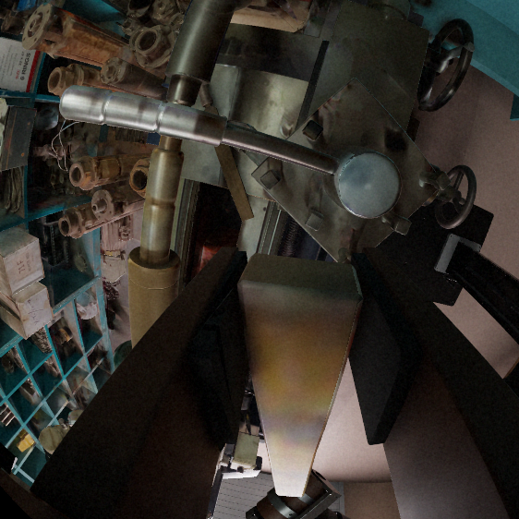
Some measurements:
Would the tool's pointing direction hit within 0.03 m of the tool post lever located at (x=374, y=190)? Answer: No.
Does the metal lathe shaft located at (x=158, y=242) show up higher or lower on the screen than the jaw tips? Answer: In the photo, the metal lathe shaft located at (x=158, y=242) appears higher than the jaw tips.
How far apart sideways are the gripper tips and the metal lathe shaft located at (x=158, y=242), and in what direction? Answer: Just about 0.153 m left.
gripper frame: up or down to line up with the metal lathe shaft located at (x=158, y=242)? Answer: Move the gripper down.
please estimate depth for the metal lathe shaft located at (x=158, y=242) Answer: Approximately 0.270 m.
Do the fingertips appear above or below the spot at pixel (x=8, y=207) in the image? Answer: In the image, the fingertips are below the spot at pixel (x=8, y=207).
